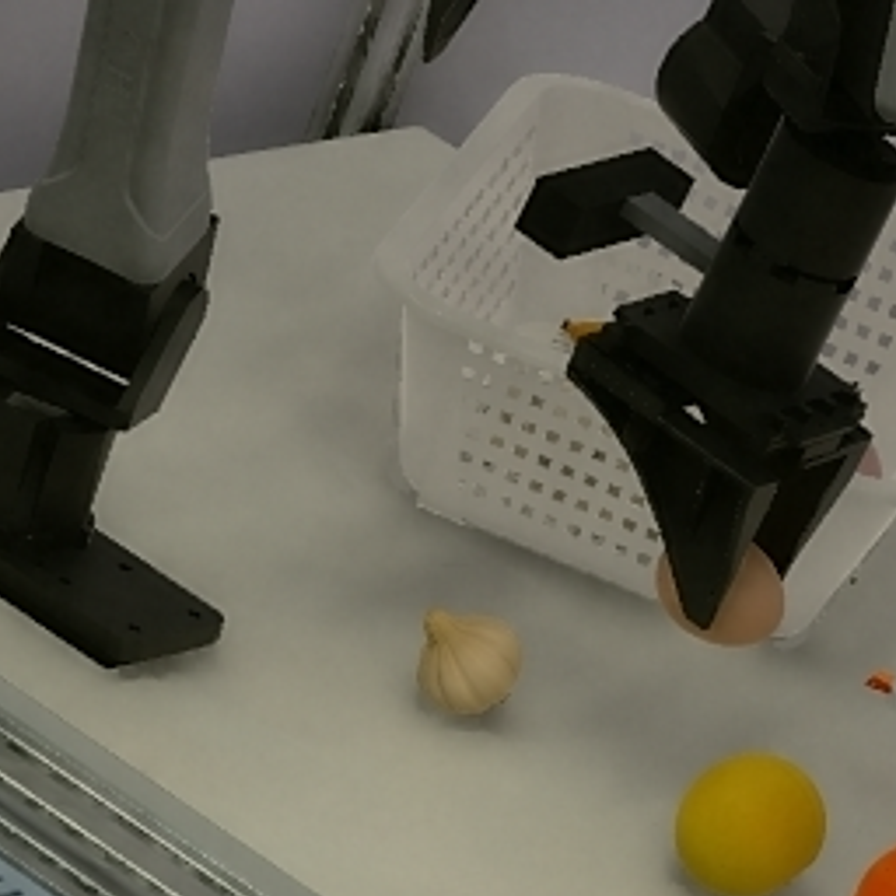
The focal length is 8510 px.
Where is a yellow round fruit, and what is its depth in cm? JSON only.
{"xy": [736, 834], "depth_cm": 347.1}
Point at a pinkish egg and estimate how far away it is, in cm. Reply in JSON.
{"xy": [747, 593], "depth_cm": 350.4}
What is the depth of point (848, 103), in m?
3.434
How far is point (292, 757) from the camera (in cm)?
348.8
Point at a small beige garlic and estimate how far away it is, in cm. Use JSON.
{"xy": [474, 673], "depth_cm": 355.1}
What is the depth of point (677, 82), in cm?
349.4
